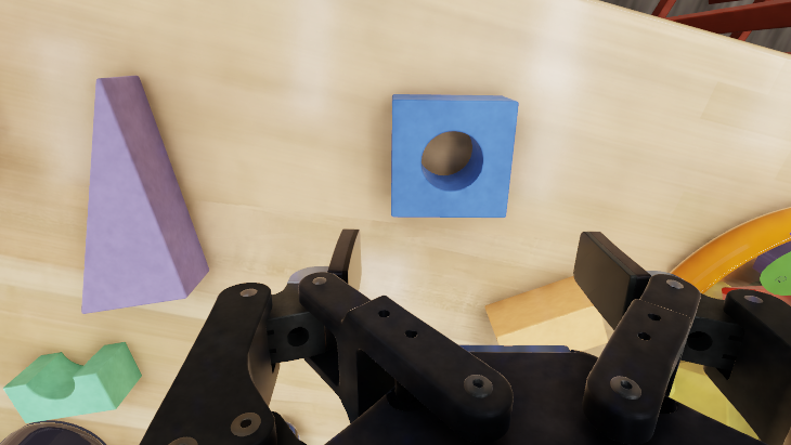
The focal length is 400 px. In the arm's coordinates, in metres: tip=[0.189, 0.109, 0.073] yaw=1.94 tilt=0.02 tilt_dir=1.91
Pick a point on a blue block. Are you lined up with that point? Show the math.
Blue block: pixel (494, 162)
Where the gripper would land: (434, 164)
Offset right in the image ≈ 0.033 m
Offset up in the image ≈ 0.011 m
Image right, in the arm's axes = (cos(yaw), sin(yaw)) = (cos(1.94), sin(1.94)) = (-0.361, 0.933)
Image up, in the arm's axes = (-sin(yaw), cos(yaw)) = (-0.933, -0.361)
Move = offset right × image right + offset up × image up = 0.033 × (-0.361, 0.933) + 0.011 × (-0.933, -0.361) = (-0.022, 0.027) m
Target = tip + move = (0.189, 0.109) + (-0.022, 0.027) = (0.167, 0.136) m
Distance to move = √((-0.022)² + 0.027²) = 0.035 m
Lined up (within 0.02 m)? 0.035 ≥ 0.02, so no
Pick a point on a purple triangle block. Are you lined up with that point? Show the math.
Purple triangle block: pixel (155, 235)
Where the gripper would land: (434, 164)
Offset right in the image ≈ -0.182 m
Offset up in the image ≈ -0.039 m
Image right, in the arm's axes = (cos(yaw), sin(yaw)) = (cos(1.94), sin(1.94)) = (-0.361, 0.933)
Image up, in the arm's axes = (-sin(yaw), cos(yaw)) = (-0.933, -0.361)
Move = offset right × image right + offset up × image up = -0.182 × (-0.361, 0.933) + (-0.039) × (-0.933, -0.361) = (0.102, -0.156) m
Target = tip + move = (0.189, 0.109) + (0.102, -0.156) = (0.291, -0.047) m
Distance to move = √(0.102² + (-0.156)²) = 0.186 m
Lined up (within 0.02 m)? 0.186 ≥ 0.02, so no
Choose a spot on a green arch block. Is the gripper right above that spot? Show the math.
Green arch block: pixel (42, 378)
Where the gripper would land: (434, 164)
Offset right in the image ≈ -0.301 m
Offset up in the image ≈ -0.168 m
Image right, in the arm's axes = (cos(yaw), sin(yaw)) = (cos(1.94), sin(1.94)) = (-0.361, 0.933)
Image up, in the arm's axes = (-sin(yaw), cos(yaw)) = (-0.933, -0.361)
Move = offset right × image right + offset up × image up = -0.301 × (-0.361, 0.933) + (-0.168) × (-0.933, -0.361) = (0.265, -0.220) m
Target = tip + move = (0.189, 0.109) + (0.265, -0.220) = (0.454, -0.111) m
Distance to move = √(0.265² + (-0.220)²) = 0.344 m
Lined up (within 0.02 m)? 0.344 ≥ 0.02, so no
